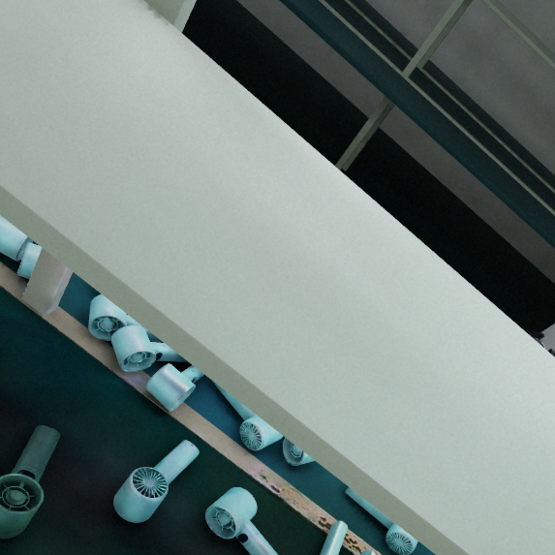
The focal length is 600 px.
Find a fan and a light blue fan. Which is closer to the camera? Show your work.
Fan: pixel (4, 516), depth ≈ 65.4 cm
Light blue fan: pixel (138, 350), depth ≈ 89.4 cm
Depths: 65.4 < 89.4
Closer: fan
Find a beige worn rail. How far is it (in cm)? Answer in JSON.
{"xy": [73, 324], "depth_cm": 91.9}
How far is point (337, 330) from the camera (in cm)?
46.8
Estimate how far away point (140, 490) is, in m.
0.760
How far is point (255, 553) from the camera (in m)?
0.845
